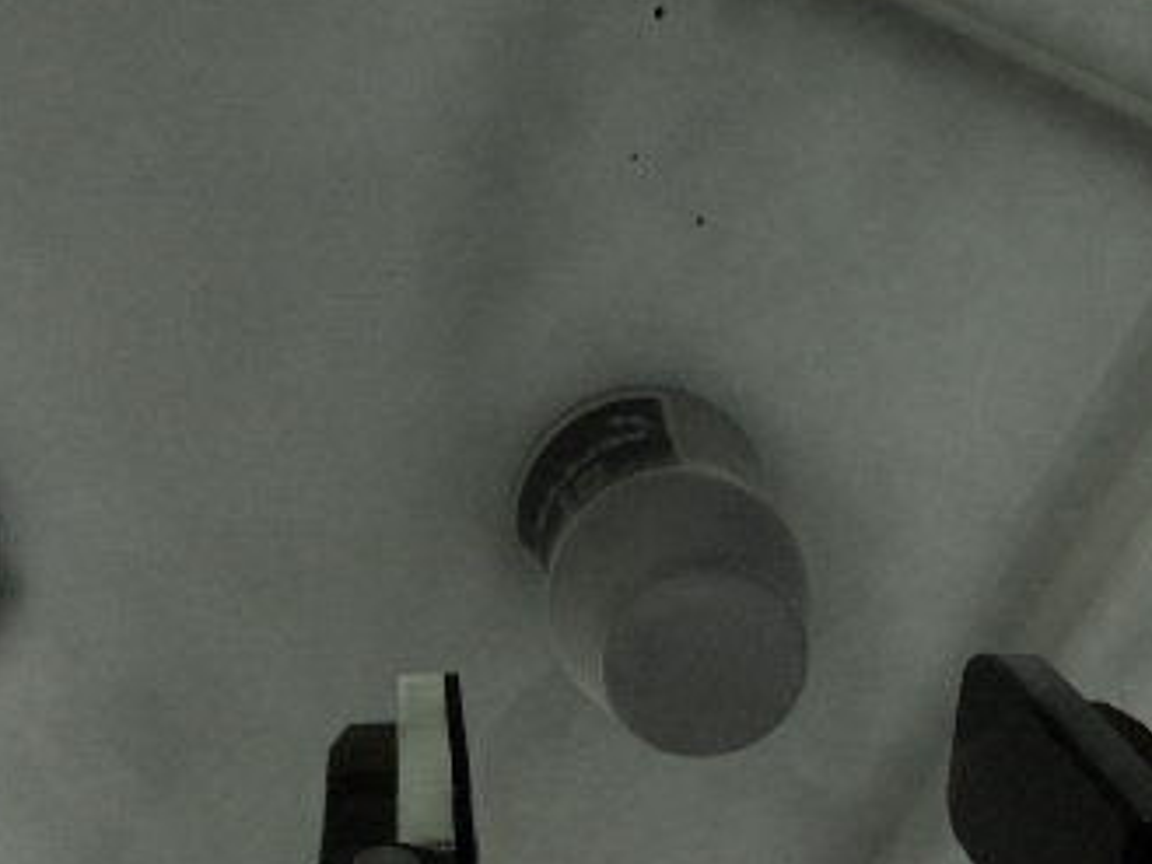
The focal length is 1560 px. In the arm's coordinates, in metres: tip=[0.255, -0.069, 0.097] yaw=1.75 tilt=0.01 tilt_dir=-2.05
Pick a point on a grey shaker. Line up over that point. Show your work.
Grey shaker: pixel (691, 540)
Going straight down, the gripper lands at: (652, 607)
Error right in the image ~ 0.007 m
Error up in the image ~ 0.005 m
Image right, in the arm's axes = (cos(yaw), sin(yaw)) = (cos(1.75), sin(1.75)) = (-0.178, 0.984)
Image up, in the arm's axes = (-sin(yaw), cos(yaw)) = (-0.984, -0.178)
Move = error right * image right + error up * image up = 0.007 * (-0.178, 0.984) + 0.005 * (-0.984, -0.178) = (-0.006, 0.006) m
Goal = tip + move = (0.255, -0.069) + (-0.006, 0.006) = (0.249, -0.063) m
Distance to move = sqrt((-0.006)**2 + 0.006**2) = 0.008 m
Lined up before the move (within 0.02 m)? 0.008 < 0.02, so yes
